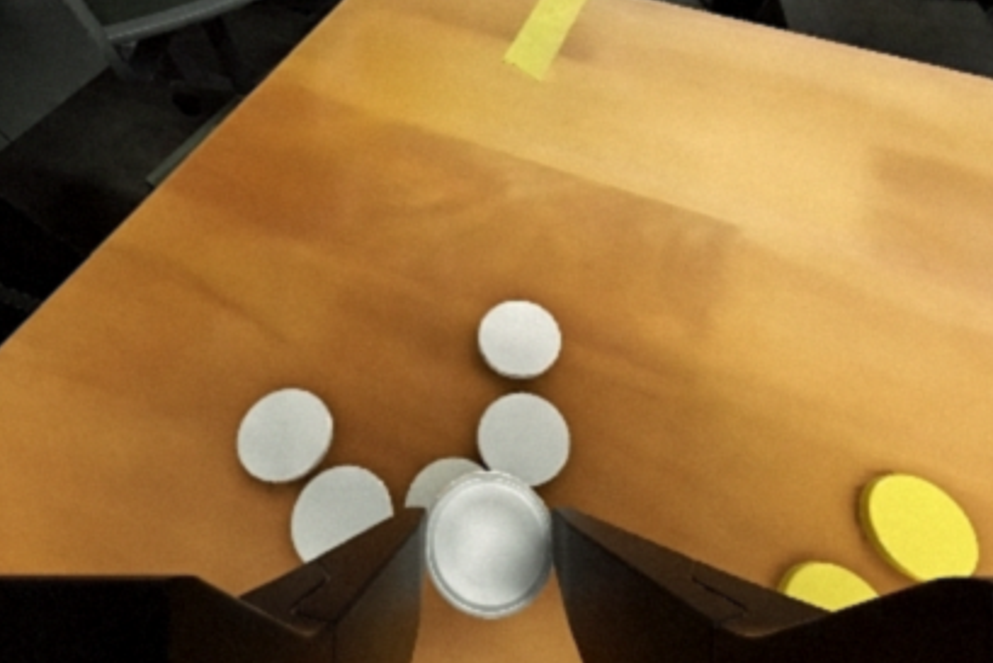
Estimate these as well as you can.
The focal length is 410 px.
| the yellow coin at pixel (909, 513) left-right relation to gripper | right |
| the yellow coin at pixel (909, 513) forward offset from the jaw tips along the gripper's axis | 2.9 cm |
